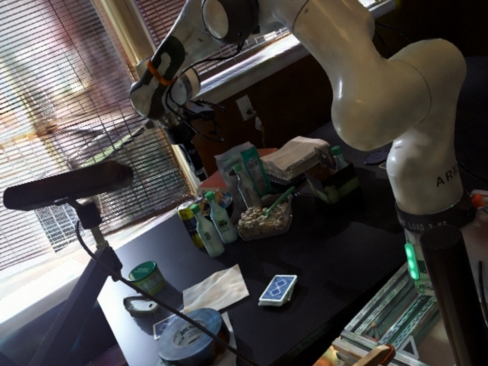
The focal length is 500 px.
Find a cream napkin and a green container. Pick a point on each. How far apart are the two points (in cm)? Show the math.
Cream napkin: at (214, 288), depth ≈ 127.7 cm
Green container: at (135, 275), depth ≈ 138.3 cm
Difference in the image plane ≈ 23.1 cm
Depth difference = 138.3 − 127.7 = 10.6 cm
Straight-line distance = √(difference in the image plane² + depth difference²) = √(23.1² + 10.6²) = 25.4 cm
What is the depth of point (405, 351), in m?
0.77
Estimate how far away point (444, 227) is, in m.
0.48
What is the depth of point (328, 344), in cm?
111.6
